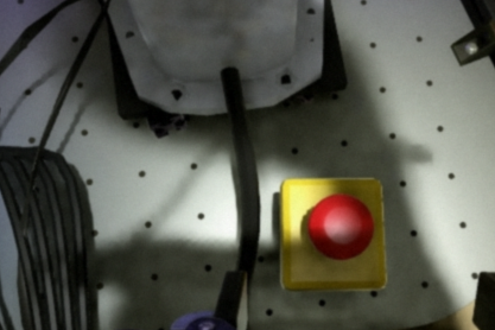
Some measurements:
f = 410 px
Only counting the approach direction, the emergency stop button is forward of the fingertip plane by 6.0 centimetres.
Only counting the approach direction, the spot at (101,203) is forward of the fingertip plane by 15.8 centimetres.
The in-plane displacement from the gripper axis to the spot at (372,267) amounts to 2.7 centimetres to the right and 2.9 centimetres down.
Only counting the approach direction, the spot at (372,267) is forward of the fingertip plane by 8.6 centimetres.
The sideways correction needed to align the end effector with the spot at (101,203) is 16.8 centimetres to the left.
